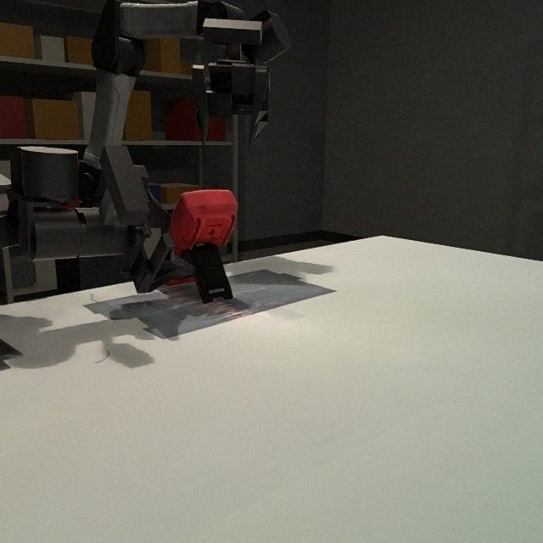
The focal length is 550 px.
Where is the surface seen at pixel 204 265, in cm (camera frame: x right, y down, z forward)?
(-9.2, -0.9, 74.9)

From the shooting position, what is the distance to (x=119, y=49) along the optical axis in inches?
41.24

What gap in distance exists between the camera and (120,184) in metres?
0.568

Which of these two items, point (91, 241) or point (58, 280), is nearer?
point (91, 241)

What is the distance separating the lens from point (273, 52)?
3.033 ft

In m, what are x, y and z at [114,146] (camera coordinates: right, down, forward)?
(-0.171, -0.137, 0.596)

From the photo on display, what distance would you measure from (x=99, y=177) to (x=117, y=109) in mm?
143

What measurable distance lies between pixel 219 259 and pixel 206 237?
0.147ft

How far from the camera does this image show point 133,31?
103.1cm

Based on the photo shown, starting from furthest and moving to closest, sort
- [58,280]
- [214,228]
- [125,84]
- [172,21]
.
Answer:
[58,280] → [125,84] → [172,21] → [214,228]

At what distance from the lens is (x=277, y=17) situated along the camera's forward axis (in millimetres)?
926

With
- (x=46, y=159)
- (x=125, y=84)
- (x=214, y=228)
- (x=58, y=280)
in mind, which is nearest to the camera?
(x=46, y=159)

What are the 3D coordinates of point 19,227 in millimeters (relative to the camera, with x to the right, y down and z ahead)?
(-274, -47, 591)

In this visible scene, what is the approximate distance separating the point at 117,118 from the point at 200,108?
310mm

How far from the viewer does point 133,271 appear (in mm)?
676

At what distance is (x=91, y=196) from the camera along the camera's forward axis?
47.48 inches

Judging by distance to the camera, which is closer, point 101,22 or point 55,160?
point 55,160

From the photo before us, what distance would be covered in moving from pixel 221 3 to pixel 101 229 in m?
0.524

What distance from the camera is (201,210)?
701mm

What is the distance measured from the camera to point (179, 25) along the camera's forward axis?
98.3cm

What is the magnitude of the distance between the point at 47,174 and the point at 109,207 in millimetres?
69

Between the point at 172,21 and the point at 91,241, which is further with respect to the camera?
the point at 172,21

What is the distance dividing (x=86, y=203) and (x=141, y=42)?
1.148 ft
